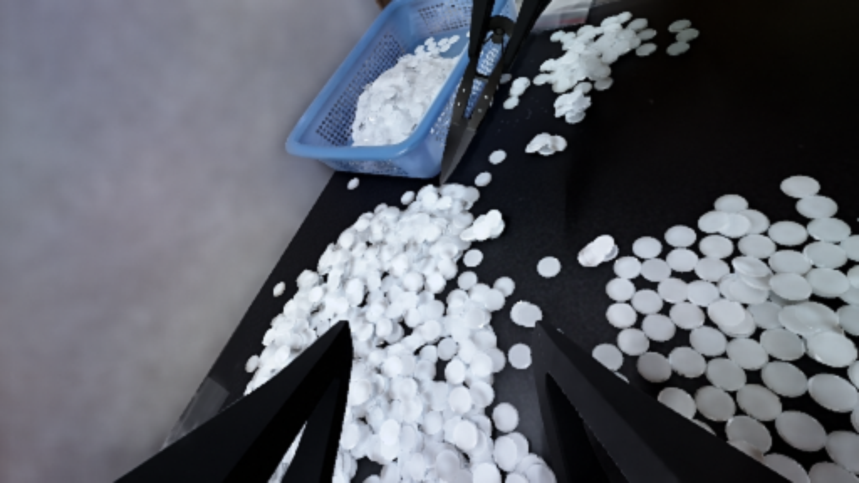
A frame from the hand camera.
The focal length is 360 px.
(1) Describe the move, relative to the hand, that would put the fingertips at the white disc at (411, 415).
Solution: Left: 1.6 cm; down: 13.2 cm; forward: 6.2 cm
(2) Estimate how far from the lens the blue mesh basket at (425, 151) is.
Solution: 32.3 cm
(3) Would you need to slide right to line up with the blue mesh basket at (425, 151)? Return a boolean.
Solution: False
(4) Report the spot at pixel (289, 354)'s offset above or below the gripper's aim line in the gripper's own frame.
Solution: Down: 15.3 cm
